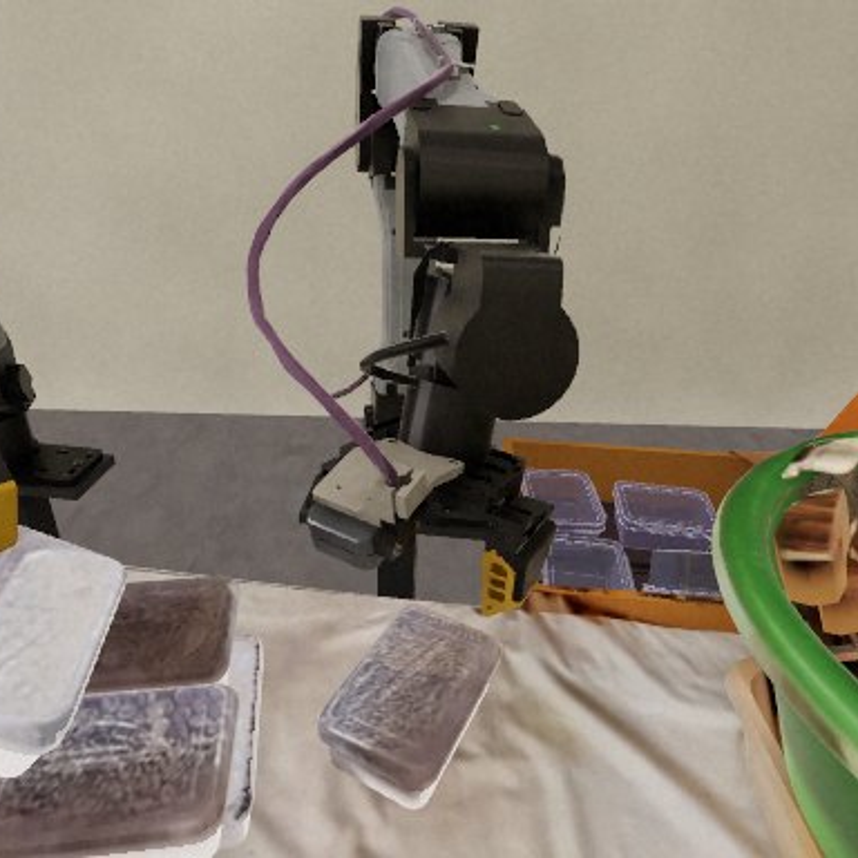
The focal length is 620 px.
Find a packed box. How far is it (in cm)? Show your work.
Location: (396, 707)
Endpoints: (360, 781), (448, 617)
Size in pixels = √((448 - 360)² + (781 - 617)²) = 186 px
Real size ≈ 13.4 cm
Depth = focal length × real size / size in pixels = 620 × 13.4 / 186 = 44.7 cm
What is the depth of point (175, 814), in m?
0.321
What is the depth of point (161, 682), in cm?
39.3
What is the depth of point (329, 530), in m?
0.313
